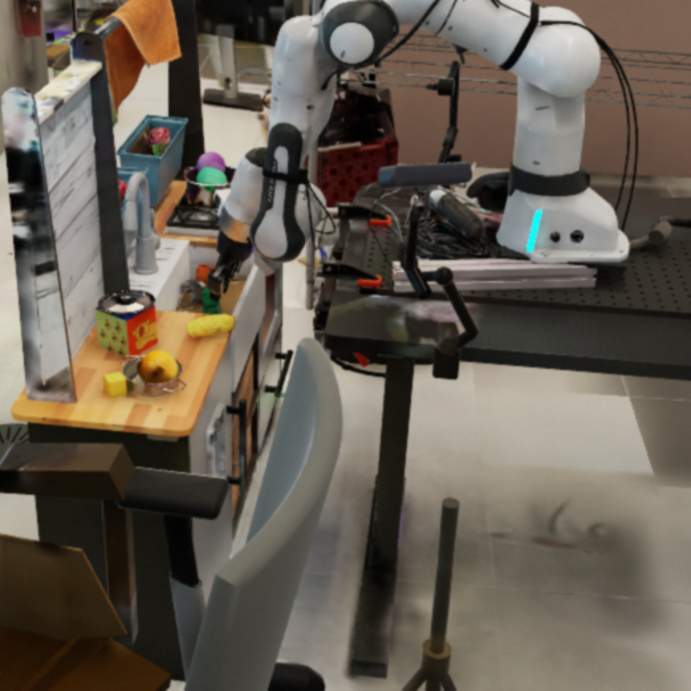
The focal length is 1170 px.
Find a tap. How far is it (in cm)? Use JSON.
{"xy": [127, 207], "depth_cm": 218.1}
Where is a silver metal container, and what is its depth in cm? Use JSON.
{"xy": [130, 368], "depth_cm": 195.3}
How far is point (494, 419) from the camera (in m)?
2.942
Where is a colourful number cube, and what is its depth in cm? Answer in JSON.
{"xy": [116, 332], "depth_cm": 201.2}
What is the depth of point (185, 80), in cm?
267.4
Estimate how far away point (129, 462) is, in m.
1.443
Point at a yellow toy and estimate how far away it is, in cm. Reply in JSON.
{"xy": [215, 322], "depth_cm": 208.5}
